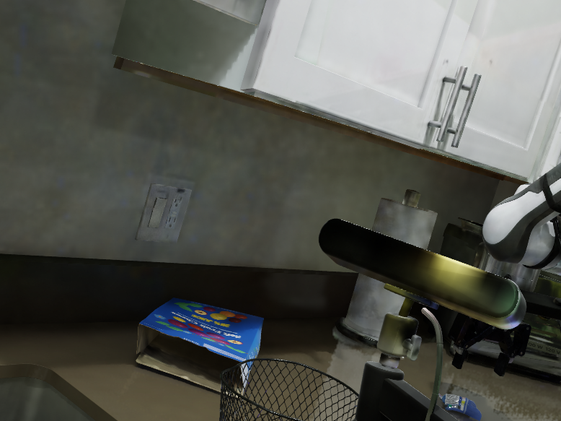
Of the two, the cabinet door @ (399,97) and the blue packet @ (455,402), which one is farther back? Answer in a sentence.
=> Of the cabinet door @ (399,97) and the blue packet @ (455,402), the one farther from the camera is the blue packet.
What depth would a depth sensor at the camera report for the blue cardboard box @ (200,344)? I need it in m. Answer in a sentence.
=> From the lens, the blue cardboard box @ (200,344) is about 1.18 m away.
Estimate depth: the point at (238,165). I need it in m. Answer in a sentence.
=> The depth of the point at (238,165) is 1.50 m.
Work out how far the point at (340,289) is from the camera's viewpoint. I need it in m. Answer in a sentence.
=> The z-distance from the camera to the point at (340,289) is 1.88 m.
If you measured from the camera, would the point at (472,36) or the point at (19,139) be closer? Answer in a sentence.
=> Of the point at (19,139) and the point at (472,36), the one nearer the lens is the point at (19,139).
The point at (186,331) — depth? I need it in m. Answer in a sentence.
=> The distance from the camera to the point at (186,331) comes out to 1.24 m.
